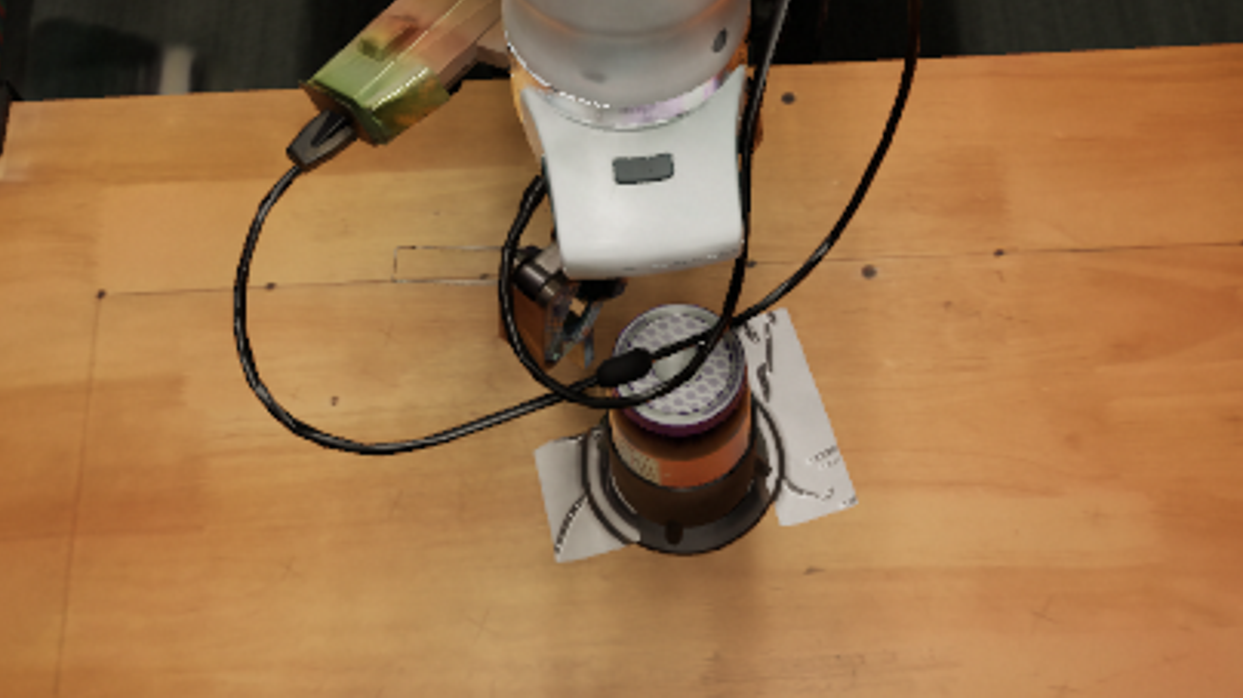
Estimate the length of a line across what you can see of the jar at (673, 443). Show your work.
Real span: about 6.8 cm
Opposite edges: (618, 454), (746, 429)
Span in pixels = sqrt((746 - 618)^2 + (454 - 429)^2) = 130 px
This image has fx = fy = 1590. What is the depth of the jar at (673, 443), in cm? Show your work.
Depth = focal length * real span / span in pixels = 1590 * 6.8 / 130 = 83.2 cm
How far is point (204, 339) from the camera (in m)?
0.94
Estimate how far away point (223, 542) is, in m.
0.87
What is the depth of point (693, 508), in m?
0.83
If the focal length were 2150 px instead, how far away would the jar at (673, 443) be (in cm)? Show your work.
Depth = focal length * real span / span in pixels = 2150 * 6.8 / 130 = 112.5 cm
